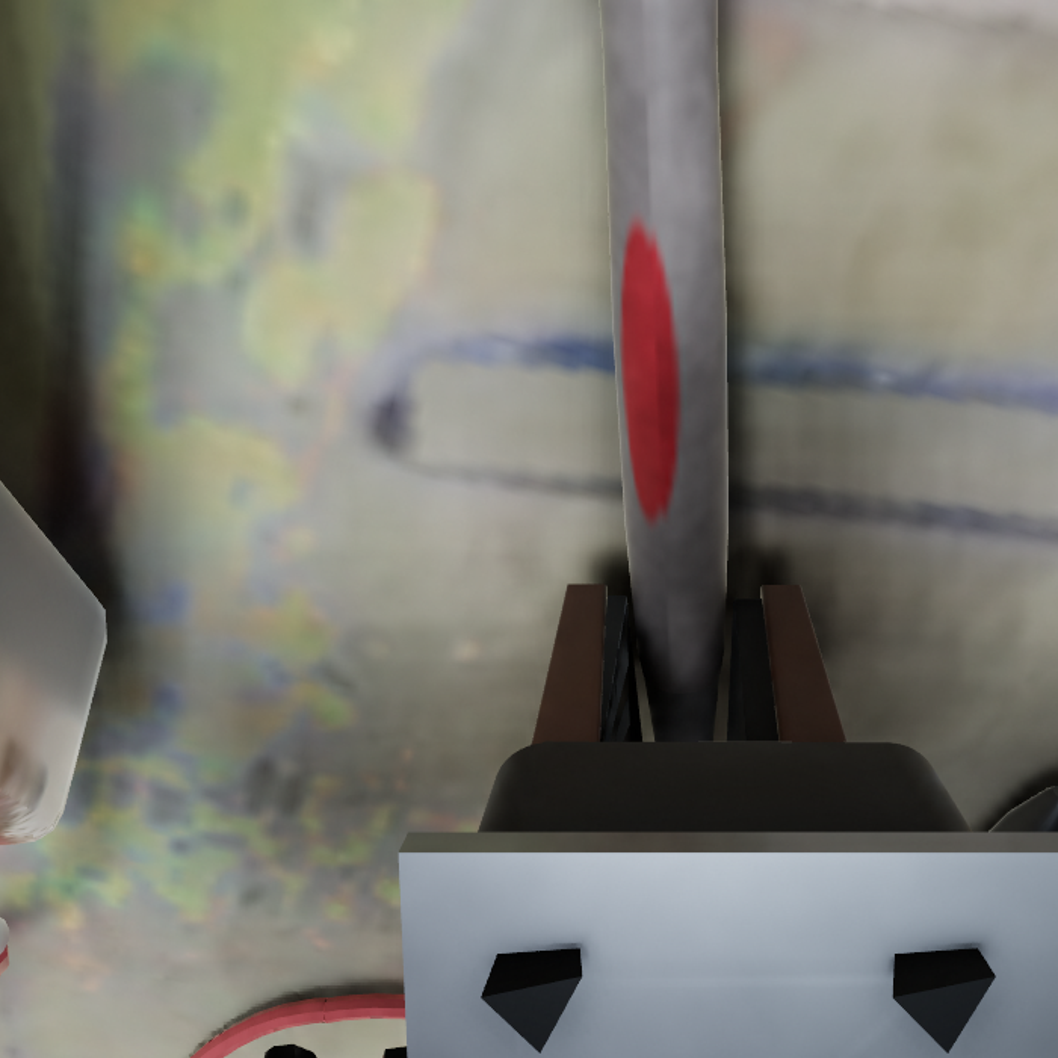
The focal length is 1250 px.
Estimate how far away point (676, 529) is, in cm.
12.3
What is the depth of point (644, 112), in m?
0.101
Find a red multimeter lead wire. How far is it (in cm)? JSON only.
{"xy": [309, 1008], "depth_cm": 18.8}
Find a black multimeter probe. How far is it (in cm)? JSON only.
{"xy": [1034, 815], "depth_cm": 16.2}
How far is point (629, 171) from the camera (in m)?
0.105
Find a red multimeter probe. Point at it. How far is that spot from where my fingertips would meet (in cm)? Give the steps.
Where the fingertips would meet: pixel (682, 683), depth ≈ 14.2 cm
Red multimeter probe: pixel (646, 108), depth ≈ 10.1 cm
Forward = object depth - fingertip depth = 10.1 - 14.2 = -4.1 cm
Right of the fingertips ≈ -0.4 cm
Down from the fingertips ≈ -5.0 cm
Distance = √(forward² + right² + down²) = √((-4.1)² + (-0.4)² + (-5.0)²) = 6.5 cm
